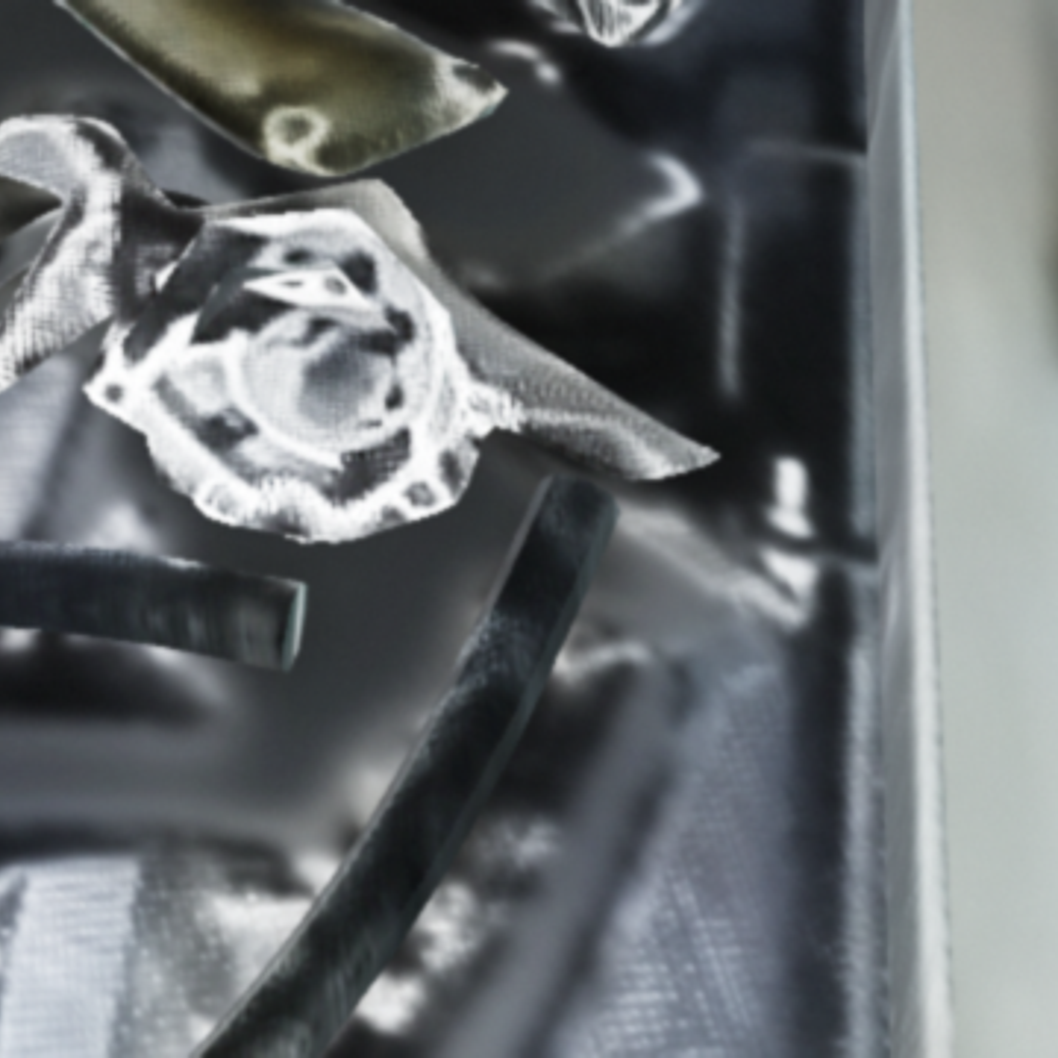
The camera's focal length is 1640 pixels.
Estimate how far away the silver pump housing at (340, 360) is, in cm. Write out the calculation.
Physical size ≈ 17.8 cm
Edges: (18, 292), (675, 432)
Size in pixels = sqrt((675 - 18)^2 + (432 - 292)^2) = 672 px
Distance from the camera = focal length * physical size / size in pixels = 1640 * 17.8 / 672 = 43.4 cm
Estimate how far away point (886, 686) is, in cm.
41.0
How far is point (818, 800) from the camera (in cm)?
40.4
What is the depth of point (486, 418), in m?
0.428
